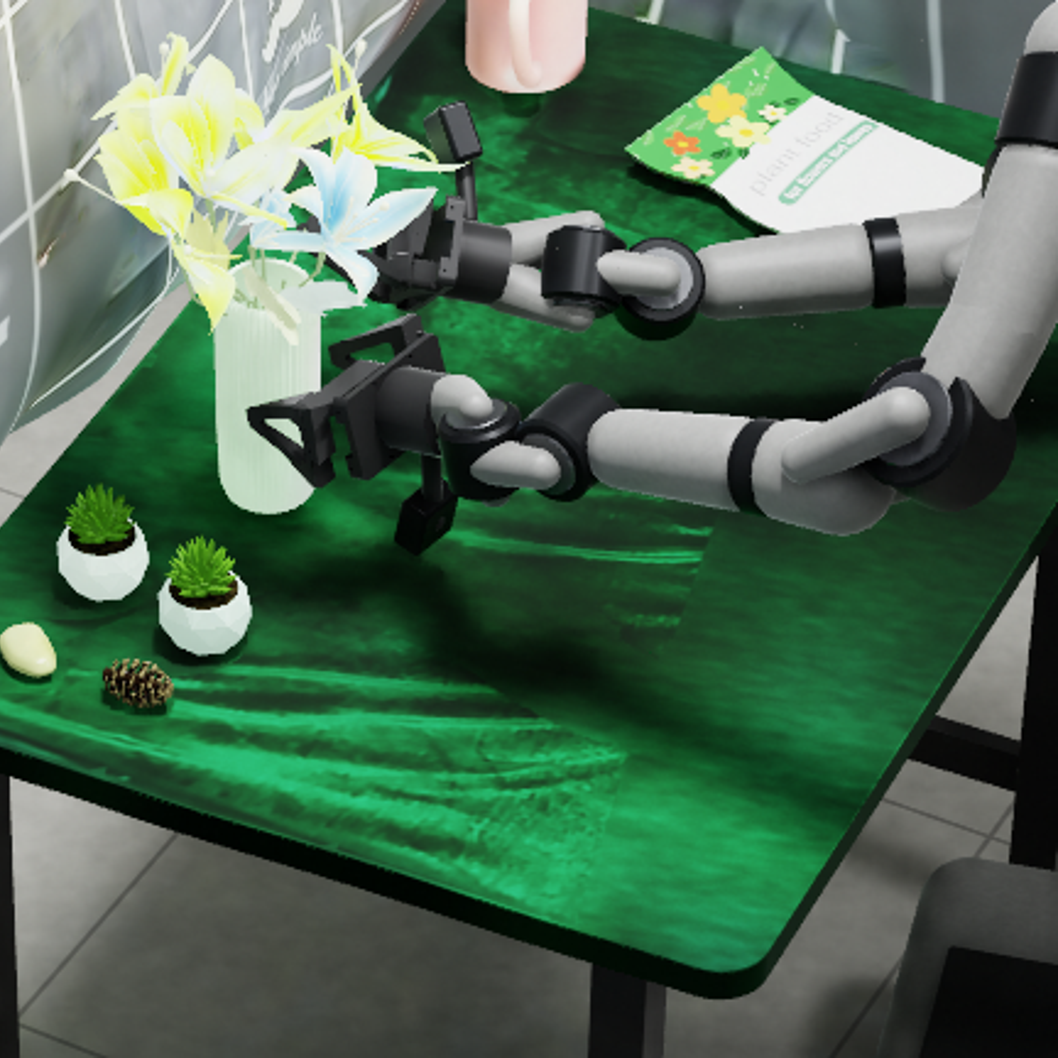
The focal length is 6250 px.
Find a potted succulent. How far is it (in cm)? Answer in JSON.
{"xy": [202, 589], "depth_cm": 428.4}
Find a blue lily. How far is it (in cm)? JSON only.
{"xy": [356, 228], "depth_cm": 428.1}
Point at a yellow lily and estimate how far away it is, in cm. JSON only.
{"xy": [251, 165], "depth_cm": 427.8}
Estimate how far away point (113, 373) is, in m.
5.800
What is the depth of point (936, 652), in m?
4.303
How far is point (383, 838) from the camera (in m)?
4.161
